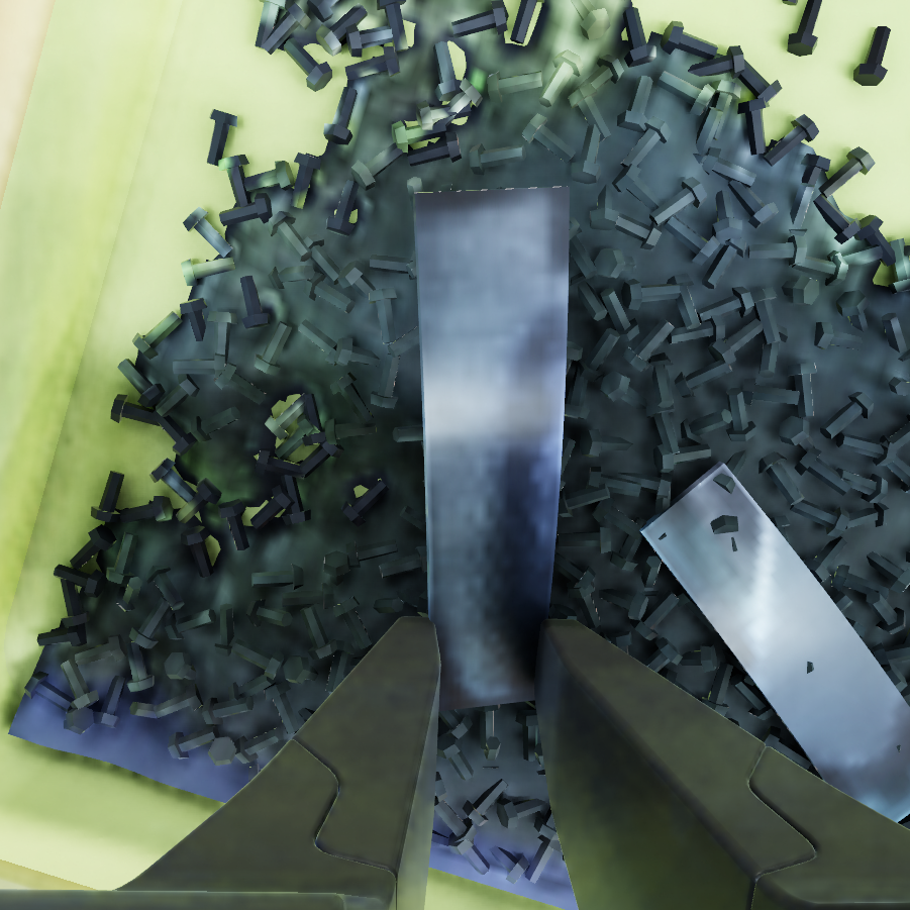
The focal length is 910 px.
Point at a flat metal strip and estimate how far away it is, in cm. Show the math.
Position in the image: (845, 737)
Endpoints: (753, 682), (843, 616)
Apparent span = sqrt((843 - 753)^2 + (682 - 616)^2) = 112 px
Actual span ≈ 1.4 cm
Depth = focal length * actual span / apparent span = 910 * 1.4 / 112 = 11.4 cm
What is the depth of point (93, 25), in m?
0.106
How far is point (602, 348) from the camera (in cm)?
11.6
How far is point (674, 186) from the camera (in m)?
0.115
